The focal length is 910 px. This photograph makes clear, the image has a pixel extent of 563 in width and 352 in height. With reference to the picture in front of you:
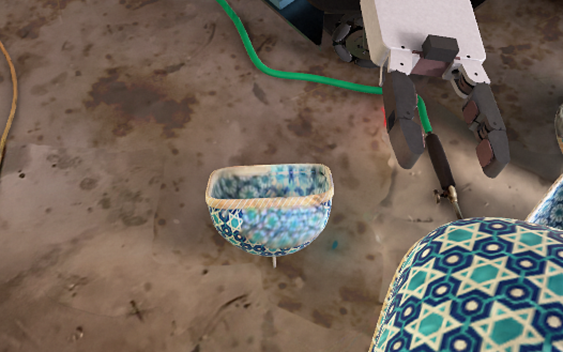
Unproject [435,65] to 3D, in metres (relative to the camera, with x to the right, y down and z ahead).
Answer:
(0.205, -0.148, 1.212)

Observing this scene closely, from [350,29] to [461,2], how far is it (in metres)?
0.500

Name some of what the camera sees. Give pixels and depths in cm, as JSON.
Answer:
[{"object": "blue patterned basket", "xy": [301, 203], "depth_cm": 147.4}]

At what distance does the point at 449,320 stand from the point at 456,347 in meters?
0.018

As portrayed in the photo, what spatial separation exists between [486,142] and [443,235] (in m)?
0.607

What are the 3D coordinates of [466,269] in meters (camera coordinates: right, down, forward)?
(0.105, 0.052, 0.520)

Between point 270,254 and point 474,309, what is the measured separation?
1.058 meters

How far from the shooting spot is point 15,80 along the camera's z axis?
1.889 m

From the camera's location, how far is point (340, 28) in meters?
1.735

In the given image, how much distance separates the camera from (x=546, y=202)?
152.0 cm

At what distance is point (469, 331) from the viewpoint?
0.489 meters

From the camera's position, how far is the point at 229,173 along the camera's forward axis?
65.79 inches

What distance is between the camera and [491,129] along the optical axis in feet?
3.797

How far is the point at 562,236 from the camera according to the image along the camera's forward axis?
1.754ft

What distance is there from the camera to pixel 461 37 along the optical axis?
4.035 feet
